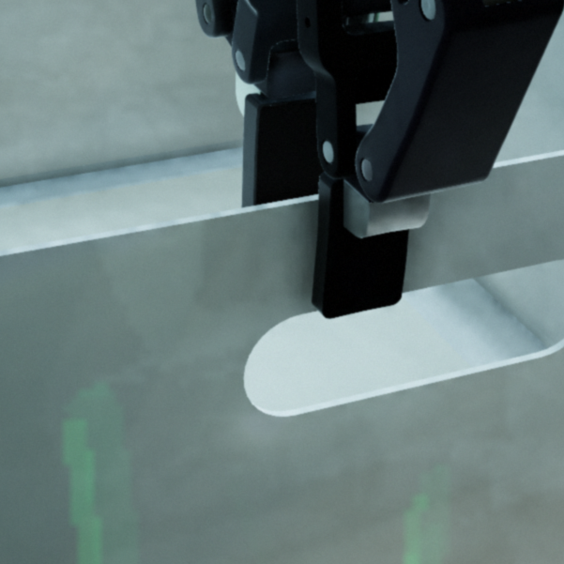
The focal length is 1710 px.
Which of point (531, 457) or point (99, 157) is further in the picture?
point (99, 157)

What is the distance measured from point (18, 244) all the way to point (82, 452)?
302 mm

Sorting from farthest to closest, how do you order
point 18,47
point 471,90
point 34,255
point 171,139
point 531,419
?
point 171,139
point 18,47
point 531,419
point 34,255
point 471,90

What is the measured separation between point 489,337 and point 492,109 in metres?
0.32

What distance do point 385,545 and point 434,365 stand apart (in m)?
0.16

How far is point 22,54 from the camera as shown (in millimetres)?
753

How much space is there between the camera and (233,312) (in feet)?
1.34

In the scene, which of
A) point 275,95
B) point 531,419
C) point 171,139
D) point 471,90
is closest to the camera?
point 471,90

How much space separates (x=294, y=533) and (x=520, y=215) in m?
0.10

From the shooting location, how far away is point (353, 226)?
387 millimetres

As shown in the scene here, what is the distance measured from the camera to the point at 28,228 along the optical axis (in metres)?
0.71

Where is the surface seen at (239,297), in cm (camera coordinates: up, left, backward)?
(-0.4, 1.0, -40.8)

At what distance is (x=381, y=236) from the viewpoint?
1.309 feet

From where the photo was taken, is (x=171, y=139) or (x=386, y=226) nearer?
(x=386, y=226)

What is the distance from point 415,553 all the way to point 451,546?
0.039 feet

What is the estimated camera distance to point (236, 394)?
42.2 cm

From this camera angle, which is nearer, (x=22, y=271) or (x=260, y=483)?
(x=22, y=271)

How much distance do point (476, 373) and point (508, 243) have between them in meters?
0.04

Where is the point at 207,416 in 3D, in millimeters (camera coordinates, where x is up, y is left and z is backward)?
(-33, 18, -422)

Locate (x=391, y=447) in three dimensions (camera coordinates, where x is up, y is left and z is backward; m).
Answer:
(-0.044, -0.029, -0.452)

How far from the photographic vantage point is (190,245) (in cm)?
39.6

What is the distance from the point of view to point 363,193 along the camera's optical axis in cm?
37.7

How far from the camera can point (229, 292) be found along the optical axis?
0.41 meters
